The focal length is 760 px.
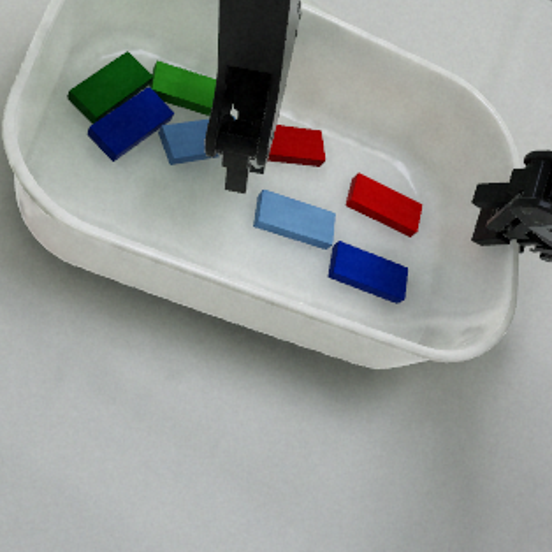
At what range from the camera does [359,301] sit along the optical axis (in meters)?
0.397

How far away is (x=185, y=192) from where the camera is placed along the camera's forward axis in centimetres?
37.7

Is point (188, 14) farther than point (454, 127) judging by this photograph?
No

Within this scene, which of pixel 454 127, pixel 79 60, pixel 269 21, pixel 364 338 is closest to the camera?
pixel 269 21

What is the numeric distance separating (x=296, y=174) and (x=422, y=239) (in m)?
0.081

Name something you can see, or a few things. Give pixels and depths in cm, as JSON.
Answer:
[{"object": "green domino", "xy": [118, 72], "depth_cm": 37.7}, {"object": "red domino", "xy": [375, 196], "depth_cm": 41.7}, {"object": "dark blue domino", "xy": [375, 276], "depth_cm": 39.7}, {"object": "light blue domino", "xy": [296, 224], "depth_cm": 38.8}]

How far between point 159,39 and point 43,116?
0.275ft

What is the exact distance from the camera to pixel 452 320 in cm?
38.7

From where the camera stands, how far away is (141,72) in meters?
0.383

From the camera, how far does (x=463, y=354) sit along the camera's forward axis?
336 mm

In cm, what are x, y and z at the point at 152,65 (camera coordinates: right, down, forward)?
(-6.6, -11.2, 39.7)

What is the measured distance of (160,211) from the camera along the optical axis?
368 millimetres

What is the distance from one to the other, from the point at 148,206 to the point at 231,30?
0.114 meters

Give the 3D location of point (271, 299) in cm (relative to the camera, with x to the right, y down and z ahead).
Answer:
(-0.2, 0.9, 30.6)

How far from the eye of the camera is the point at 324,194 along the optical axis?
16.25 inches

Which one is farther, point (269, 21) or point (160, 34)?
point (160, 34)

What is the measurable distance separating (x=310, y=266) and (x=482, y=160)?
0.111 m

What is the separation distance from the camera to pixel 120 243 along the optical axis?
0.288m
